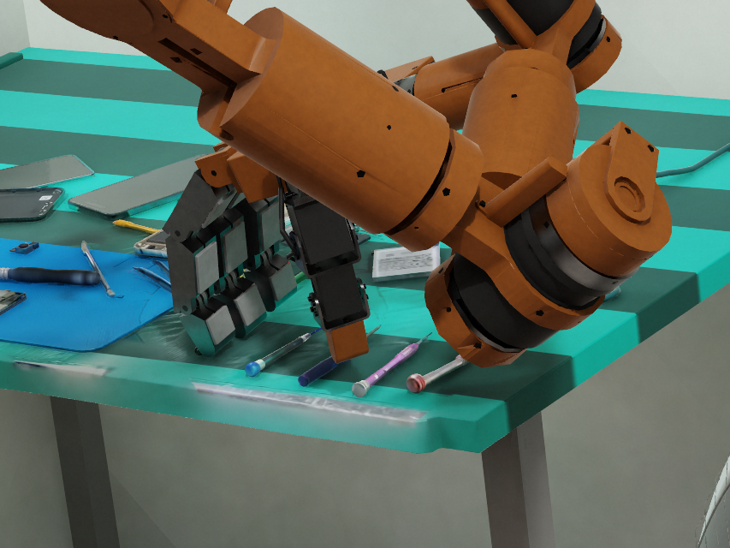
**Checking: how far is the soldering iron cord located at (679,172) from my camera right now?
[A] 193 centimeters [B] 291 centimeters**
[B] 291 centimeters

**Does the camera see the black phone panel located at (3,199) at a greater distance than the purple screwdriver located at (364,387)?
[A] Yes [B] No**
[A] Yes

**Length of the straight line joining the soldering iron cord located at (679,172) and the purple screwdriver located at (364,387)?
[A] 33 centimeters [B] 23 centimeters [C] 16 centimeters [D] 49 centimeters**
[D] 49 centimeters

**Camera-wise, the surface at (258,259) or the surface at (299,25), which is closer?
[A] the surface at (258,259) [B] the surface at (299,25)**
[B] the surface at (299,25)

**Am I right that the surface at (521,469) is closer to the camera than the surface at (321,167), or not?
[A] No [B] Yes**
[A] No

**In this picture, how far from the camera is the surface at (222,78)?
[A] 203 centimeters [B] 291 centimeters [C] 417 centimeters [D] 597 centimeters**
[A] 203 centimeters

